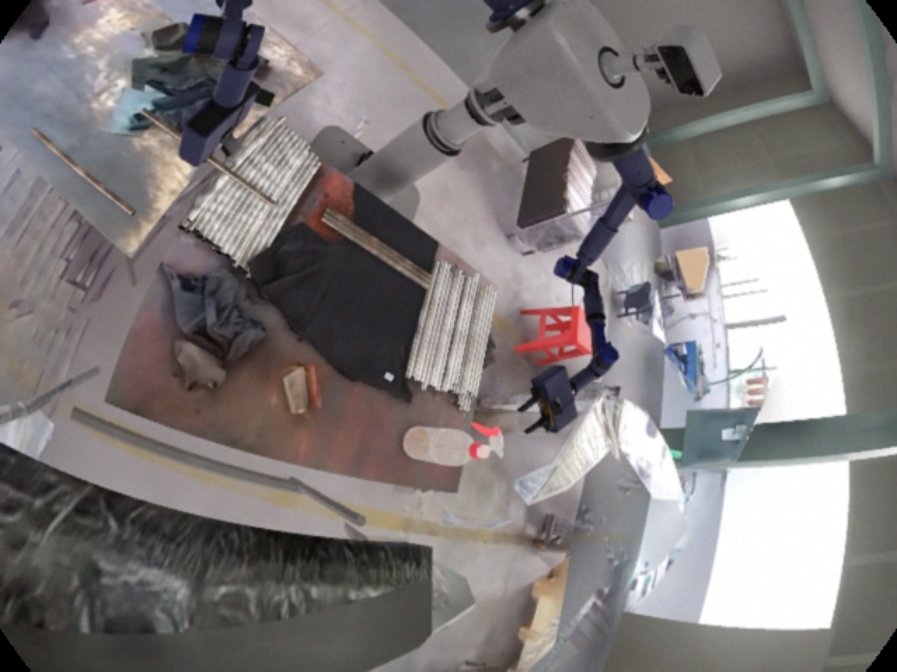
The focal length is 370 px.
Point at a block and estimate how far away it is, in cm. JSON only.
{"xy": [292, 385], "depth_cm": 70.6}
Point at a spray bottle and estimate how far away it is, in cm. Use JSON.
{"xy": [454, 451], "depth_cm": 77.4}
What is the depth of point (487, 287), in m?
1.14
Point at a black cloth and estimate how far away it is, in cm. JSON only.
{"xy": [370, 319], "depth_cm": 87.8}
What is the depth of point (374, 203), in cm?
92.4
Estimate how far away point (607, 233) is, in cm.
99.3
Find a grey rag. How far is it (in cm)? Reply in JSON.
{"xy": [195, 311], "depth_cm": 56.9}
